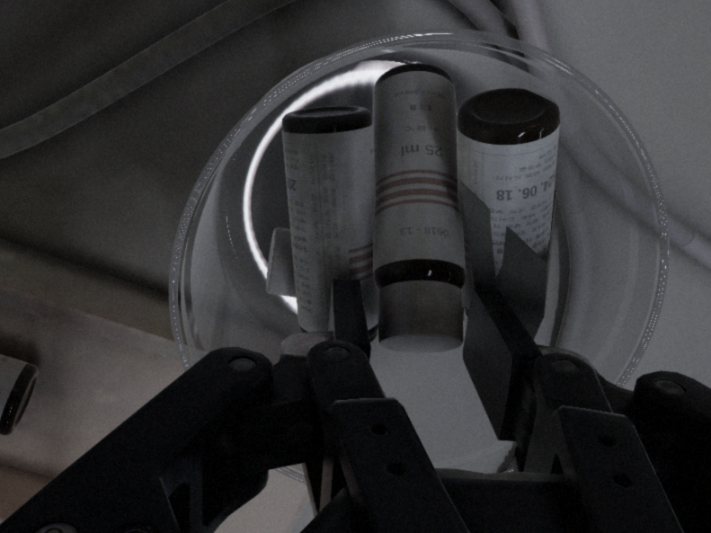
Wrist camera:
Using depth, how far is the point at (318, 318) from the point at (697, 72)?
About 14.6 centimeters.
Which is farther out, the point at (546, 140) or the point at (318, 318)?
The point at (318, 318).
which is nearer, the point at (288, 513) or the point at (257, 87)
The point at (257, 87).
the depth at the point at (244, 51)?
About 19.0 centimeters.
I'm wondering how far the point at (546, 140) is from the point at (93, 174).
About 13.5 centimeters.
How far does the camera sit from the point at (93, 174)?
About 19.9 centimeters.
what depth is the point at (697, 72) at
About 21.2 centimeters.
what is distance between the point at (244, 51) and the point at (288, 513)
About 15.4 centimeters.
